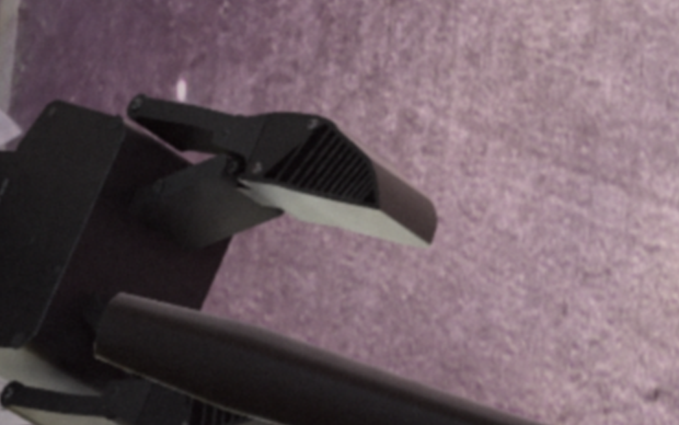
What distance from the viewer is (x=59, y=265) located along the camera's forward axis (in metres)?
1.199

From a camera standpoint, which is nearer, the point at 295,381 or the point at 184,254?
the point at 295,381

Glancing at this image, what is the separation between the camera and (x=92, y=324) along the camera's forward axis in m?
1.198

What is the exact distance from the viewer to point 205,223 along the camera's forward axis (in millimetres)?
1213

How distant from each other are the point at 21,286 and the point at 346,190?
0.115 meters

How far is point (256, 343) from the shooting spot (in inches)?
40.76

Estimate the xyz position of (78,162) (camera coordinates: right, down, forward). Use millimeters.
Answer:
(-77, -15, 1216)

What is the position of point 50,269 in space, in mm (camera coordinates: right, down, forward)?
(-84, 17, 1201)

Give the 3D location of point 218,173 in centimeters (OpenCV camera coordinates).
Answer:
(-3.5, -1.1, 119.0)

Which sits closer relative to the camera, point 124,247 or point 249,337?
point 249,337

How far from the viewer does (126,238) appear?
1211 millimetres

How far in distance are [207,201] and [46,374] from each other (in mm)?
70

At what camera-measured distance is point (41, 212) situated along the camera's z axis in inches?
47.90

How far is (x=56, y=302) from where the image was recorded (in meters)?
1.197

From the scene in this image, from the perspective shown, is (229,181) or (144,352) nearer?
(144,352)

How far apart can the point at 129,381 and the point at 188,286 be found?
6.1cm

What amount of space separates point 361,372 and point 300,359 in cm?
1.6

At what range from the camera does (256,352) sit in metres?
1.033

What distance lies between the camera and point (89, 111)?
122.4 centimetres

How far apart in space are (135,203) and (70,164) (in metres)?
0.024

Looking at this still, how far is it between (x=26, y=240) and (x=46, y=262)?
1.5 centimetres
